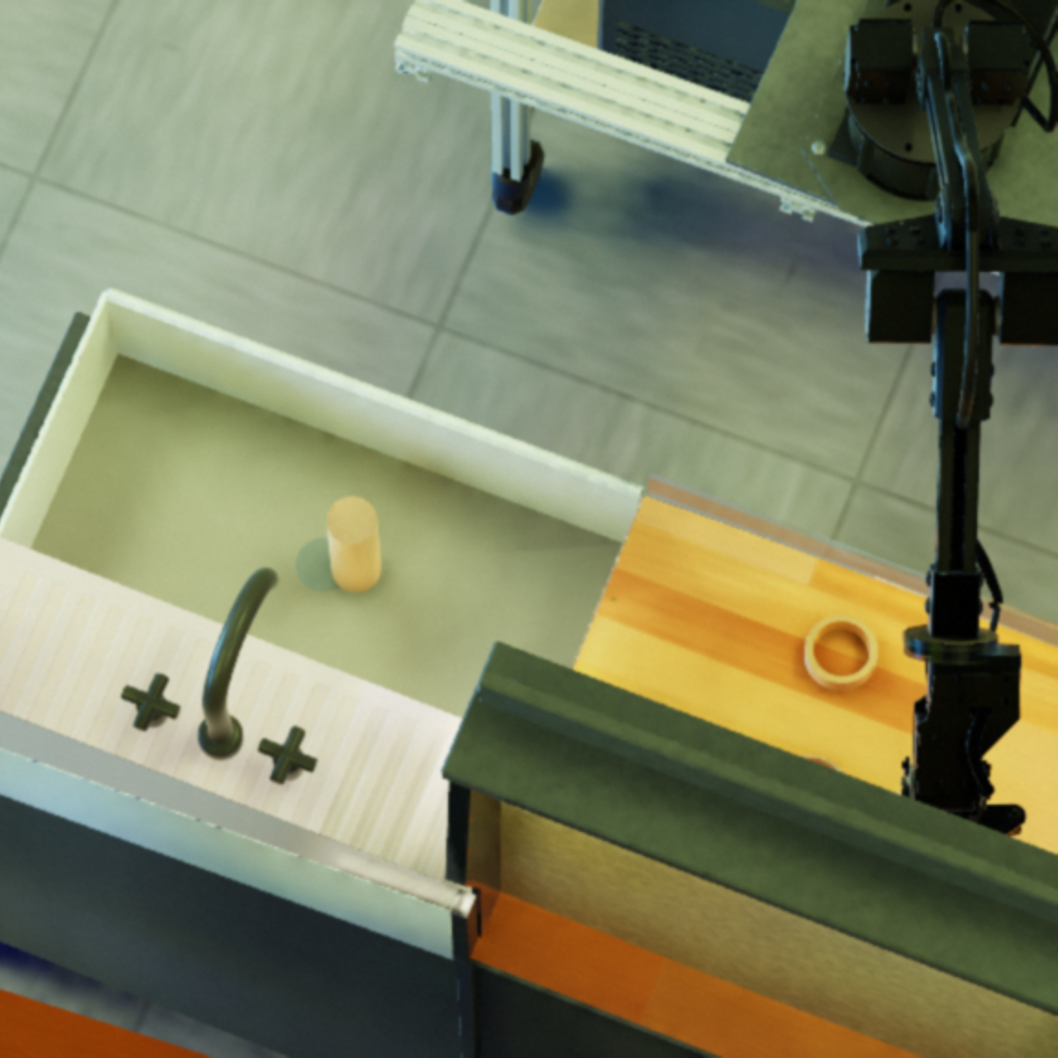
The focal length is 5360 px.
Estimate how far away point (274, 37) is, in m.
3.77
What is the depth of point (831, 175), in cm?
305.7
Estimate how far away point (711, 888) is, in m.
2.81
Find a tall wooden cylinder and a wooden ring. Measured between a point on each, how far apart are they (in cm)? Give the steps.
Tall wooden cylinder: at (353, 562), depth ≈ 311.7 cm
Wooden ring: at (832, 621), depth ≈ 303.1 cm
Difference in the image plane ≈ 26.9 cm
Depth difference = 311.7 - 303.1 = 8.6 cm
Distance = √(difference in the image plane² + depth difference²) = √(26.9² + 8.6²) = 28.2 cm
